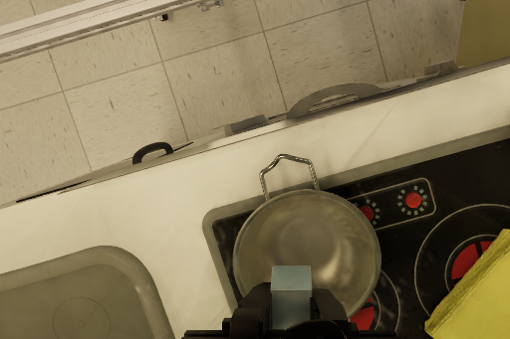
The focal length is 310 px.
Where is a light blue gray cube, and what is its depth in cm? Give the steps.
Location: (290, 304)
Edge pixels: (271, 297), (311, 297)
Size in the image = 311 - 271 = 40 px
Actual size: about 2.2 cm
Depth = focal length * actual size / size in the image = 310 * 2.2 / 40 = 17.1 cm
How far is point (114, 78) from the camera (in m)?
0.898
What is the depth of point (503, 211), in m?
0.232
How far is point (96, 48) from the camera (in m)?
0.890
